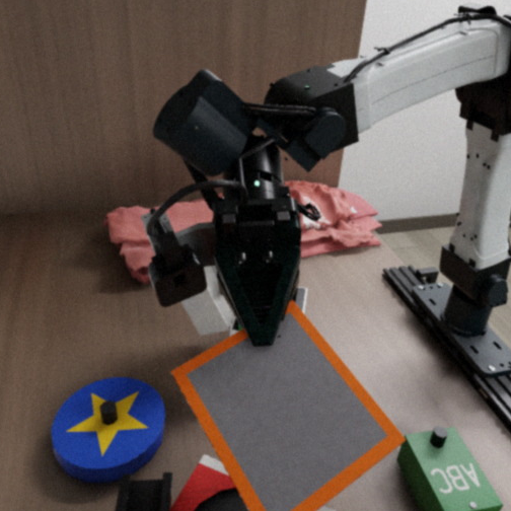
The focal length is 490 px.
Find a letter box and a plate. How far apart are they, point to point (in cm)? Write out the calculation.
Letter box: pixel (439, 475), depth ≈ 53.2 cm
Plate: pixel (326, 438), depth ≈ 31.0 cm
Difference across the image ≈ 20.0 cm
Depth difference = 53.2 − 31.0 = 22.2 cm
Total distance = √(difference across the image² + depth difference²) = √(20.0² + 22.2²) = 29.9 cm
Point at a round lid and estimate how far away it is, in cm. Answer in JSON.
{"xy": [114, 429], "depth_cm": 57.6}
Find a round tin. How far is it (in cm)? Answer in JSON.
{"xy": [129, 467], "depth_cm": 55.1}
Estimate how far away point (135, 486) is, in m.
0.430
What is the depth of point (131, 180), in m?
1.073
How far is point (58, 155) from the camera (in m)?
1.000
